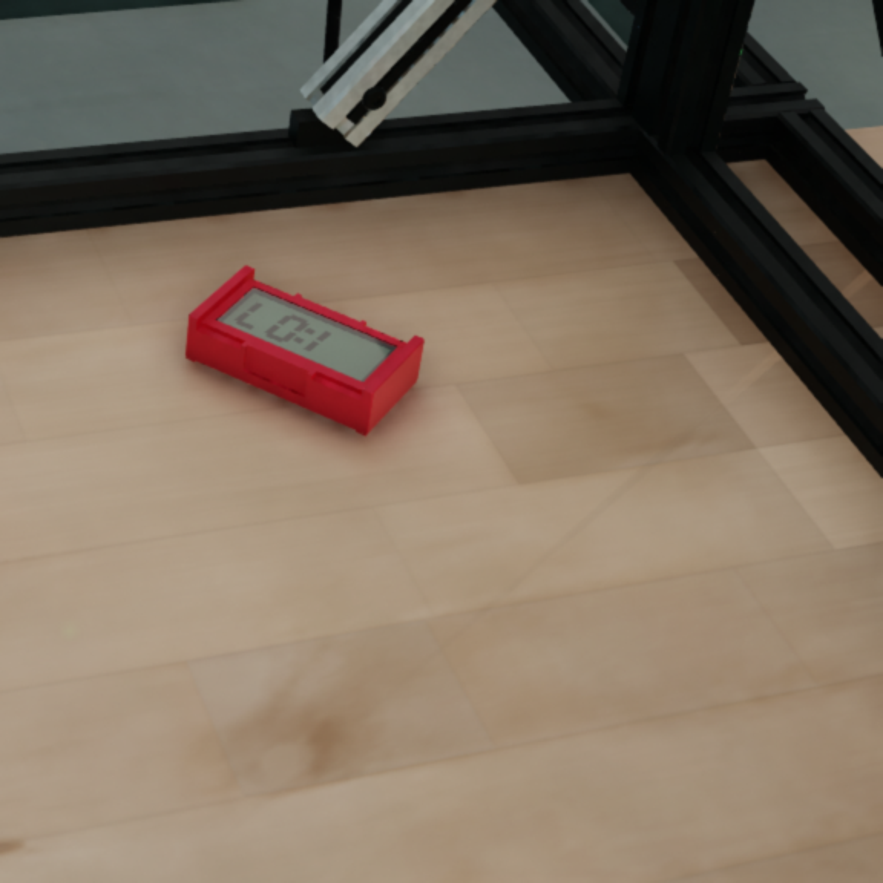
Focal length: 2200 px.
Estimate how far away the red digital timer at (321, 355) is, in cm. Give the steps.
Actual size ~ 6.6 cm
Opposite edges: (201, 303), (406, 392)
Apparent size = sqrt((406 - 201)**2 + (392 - 303)**2) = 223 px
Depth = focal length * actual size / apparent size = 2200 * 6.6 / 223 = 65.1 cm
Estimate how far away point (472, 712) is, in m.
0.555
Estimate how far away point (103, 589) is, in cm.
57.6
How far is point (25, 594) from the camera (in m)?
0.571
